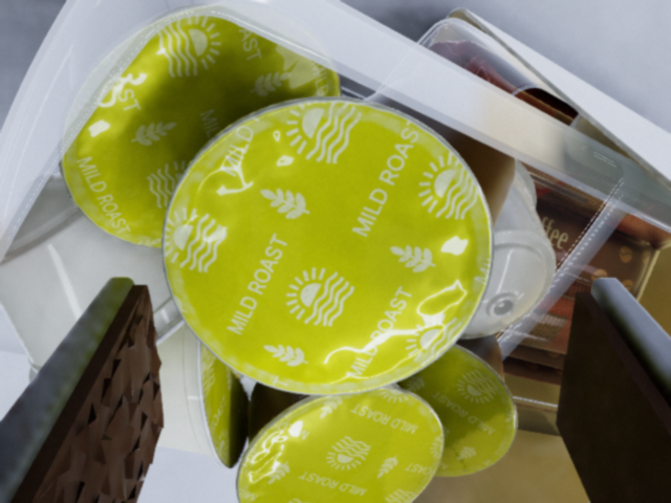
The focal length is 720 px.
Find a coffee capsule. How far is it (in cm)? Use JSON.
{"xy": [276, 259], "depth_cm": 11.3}
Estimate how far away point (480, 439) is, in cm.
20.3
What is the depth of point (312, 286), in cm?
11.5
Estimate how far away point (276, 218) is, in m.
0.110
